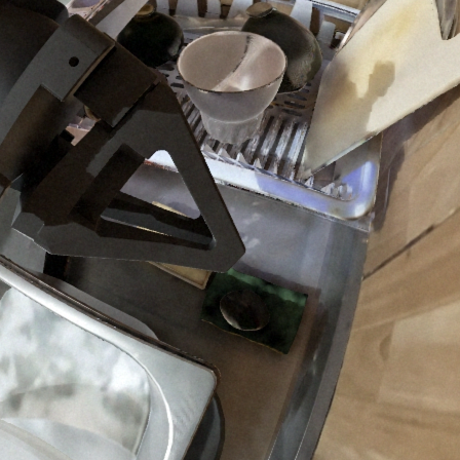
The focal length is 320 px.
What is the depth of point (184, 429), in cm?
19.0
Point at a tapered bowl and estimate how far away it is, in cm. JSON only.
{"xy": [199, 73], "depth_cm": 34.6}
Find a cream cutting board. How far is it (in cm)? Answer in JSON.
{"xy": [401, 41], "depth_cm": 21.4}
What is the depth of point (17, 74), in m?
0.077
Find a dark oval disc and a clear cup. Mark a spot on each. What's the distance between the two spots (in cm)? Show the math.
Dark oval disc: pixel (241, 306), depth ≈ 30.4 cm
Clear cup: pixel (215, 128), depth ≈ 35.9 cm
Gap in the image plane ≈ 19.5 cm
Depth gap = 35.9 − 30.4 = 5.5 cm
Total distance = √(gap in the image plane² + depth gap²) = √(19.5² + 5.5²) = 20.3 cm
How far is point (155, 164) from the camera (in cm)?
37.5
